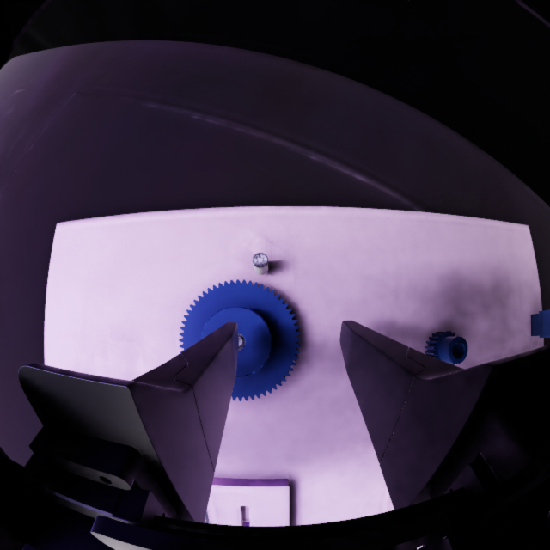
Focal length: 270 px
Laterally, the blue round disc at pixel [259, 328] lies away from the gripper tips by 1.3 centimetres to the left.
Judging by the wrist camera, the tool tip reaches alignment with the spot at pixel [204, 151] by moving up.
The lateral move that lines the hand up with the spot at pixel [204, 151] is 5.3 centimetres to the left.
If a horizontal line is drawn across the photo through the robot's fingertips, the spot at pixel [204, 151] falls above it.
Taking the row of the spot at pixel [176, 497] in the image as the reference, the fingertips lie above it.
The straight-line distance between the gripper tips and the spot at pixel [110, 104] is 25.3 centimetres.
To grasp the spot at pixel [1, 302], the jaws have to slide left.
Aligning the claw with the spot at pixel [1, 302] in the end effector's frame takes 23.8 centimetres to the left and 1.1 centimetres down.
